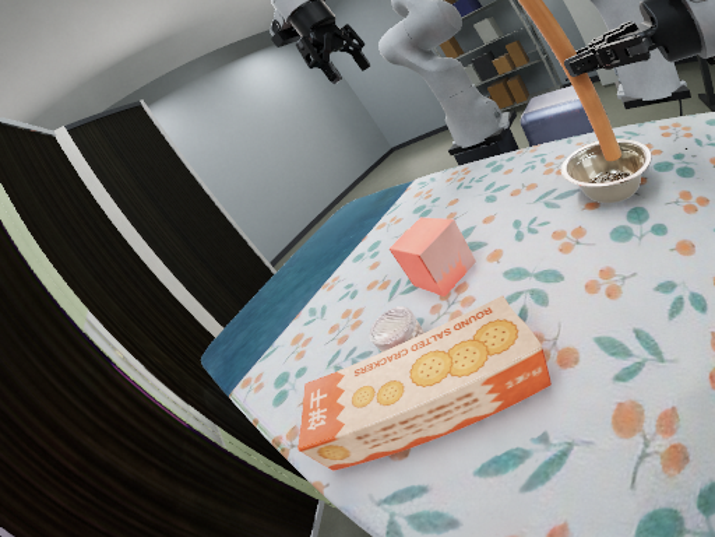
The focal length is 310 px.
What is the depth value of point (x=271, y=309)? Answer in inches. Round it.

28 inches

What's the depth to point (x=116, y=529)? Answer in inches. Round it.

14 inches

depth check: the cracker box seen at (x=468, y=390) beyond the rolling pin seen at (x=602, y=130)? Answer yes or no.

no

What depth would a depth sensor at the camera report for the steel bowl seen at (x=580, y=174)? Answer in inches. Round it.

14 inches

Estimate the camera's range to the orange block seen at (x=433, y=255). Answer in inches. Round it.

14 inches

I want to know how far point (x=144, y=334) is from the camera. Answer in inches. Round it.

29 inches

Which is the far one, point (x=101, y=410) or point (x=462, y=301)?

point (x=101, y=410)

